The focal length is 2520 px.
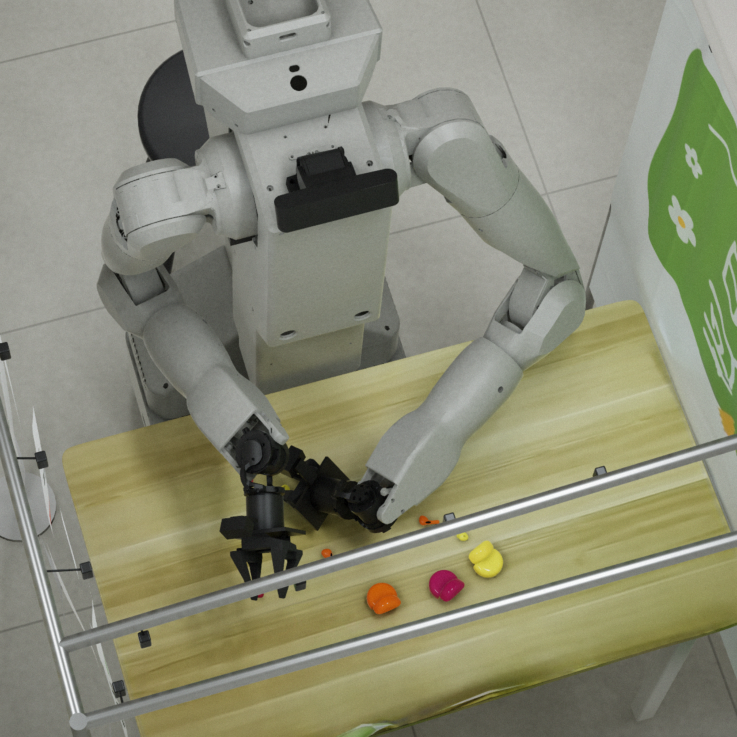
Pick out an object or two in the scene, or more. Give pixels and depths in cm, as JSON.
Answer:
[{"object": "orange charging case", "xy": [382, 601], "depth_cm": 403.0}, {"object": "magenta charging case", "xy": [444, 578], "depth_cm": 406.3}, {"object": "yellow charging case", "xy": [483, 554], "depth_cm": 406.8}]

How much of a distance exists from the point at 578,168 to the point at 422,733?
4.082 ft

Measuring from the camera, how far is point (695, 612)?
13.400ft

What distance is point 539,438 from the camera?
4190 millimetres

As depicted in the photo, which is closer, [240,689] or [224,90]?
[224,90]

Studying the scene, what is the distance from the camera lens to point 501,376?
3.98m

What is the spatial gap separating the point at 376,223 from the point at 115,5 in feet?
6.16

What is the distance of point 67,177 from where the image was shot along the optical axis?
16.948ft

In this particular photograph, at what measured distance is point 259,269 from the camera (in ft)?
12.35

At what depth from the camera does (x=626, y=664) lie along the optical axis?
15.796ft

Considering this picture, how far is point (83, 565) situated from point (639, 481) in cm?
128.7

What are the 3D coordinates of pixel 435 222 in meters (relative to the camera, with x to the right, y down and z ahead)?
(0.137, -0.299, 5.160)

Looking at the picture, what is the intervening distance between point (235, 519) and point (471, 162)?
2.075 feet

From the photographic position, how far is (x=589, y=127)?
5.26m

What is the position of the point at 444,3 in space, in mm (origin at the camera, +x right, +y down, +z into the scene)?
(162, -776, 5360)

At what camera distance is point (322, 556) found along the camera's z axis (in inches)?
161.24

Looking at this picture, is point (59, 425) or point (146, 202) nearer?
point (146, 202)
